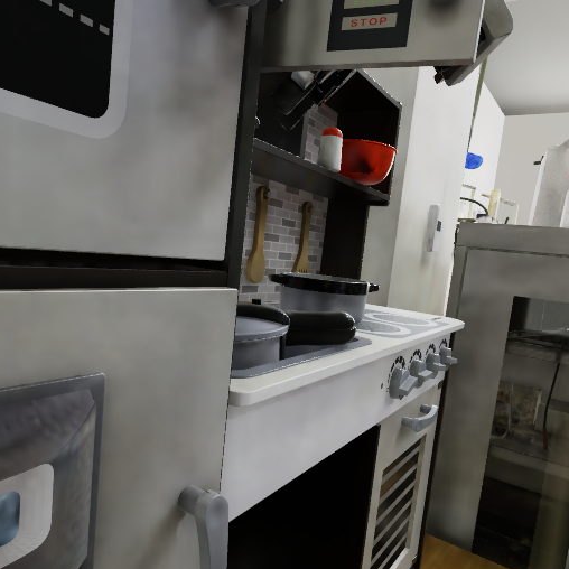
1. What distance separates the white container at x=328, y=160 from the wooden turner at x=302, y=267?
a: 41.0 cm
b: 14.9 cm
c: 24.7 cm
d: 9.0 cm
c
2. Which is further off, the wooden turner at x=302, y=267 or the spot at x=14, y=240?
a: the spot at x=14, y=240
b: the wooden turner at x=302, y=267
b
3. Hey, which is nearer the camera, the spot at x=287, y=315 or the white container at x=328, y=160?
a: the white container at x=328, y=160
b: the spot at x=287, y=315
b
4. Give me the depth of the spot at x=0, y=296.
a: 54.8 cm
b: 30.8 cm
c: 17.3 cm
c
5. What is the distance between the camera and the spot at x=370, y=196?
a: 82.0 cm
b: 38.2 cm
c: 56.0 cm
a
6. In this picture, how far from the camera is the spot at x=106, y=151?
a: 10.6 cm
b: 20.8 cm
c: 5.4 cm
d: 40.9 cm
b
